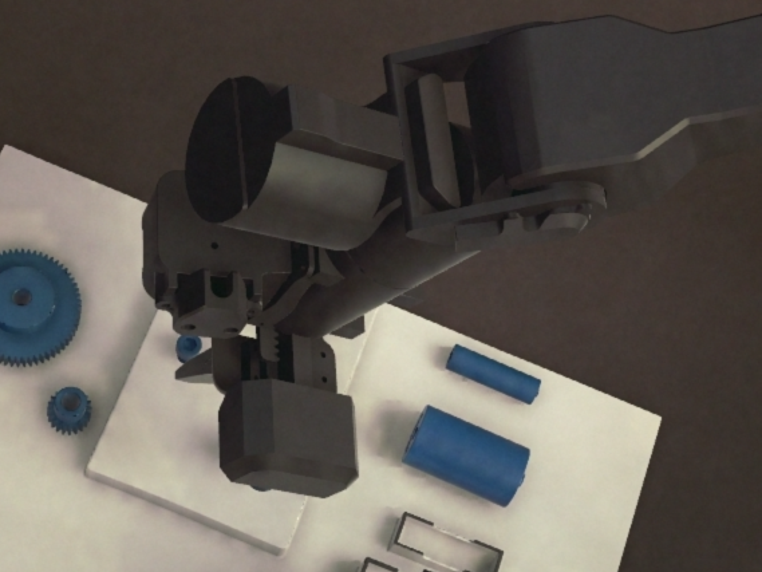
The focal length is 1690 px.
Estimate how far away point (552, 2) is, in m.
1.021
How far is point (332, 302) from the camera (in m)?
0.720
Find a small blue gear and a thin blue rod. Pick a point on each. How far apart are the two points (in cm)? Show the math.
Small blue gear: pixel (64, 418), depth: about 83.7 cm
Thin blue rod: pixel (506, 381), depth: about 89.2 cm
Gap across the image: about 22.4 cm
Depth gap = 89.2 - 83.7 = 5.5 cm
Distance = sqrt(gap across the image^2 + depth gap^2) = sqrt(22.4^2 + 5.5^2) = 23.1 cm
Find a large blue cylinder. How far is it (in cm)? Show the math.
Pixel: (492, 457)
Edges: (412, 432), (523, 481)
Size in pixels = sqrt((523 - 412)^2 + (481 - 432)^2) = 121 px
Actual size: about 6.1 cm
Distance from the camera = focal length * actual size / size in pixels = 1690 * 6.1 / 121 = 85.2 cm
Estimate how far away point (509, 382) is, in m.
0.892
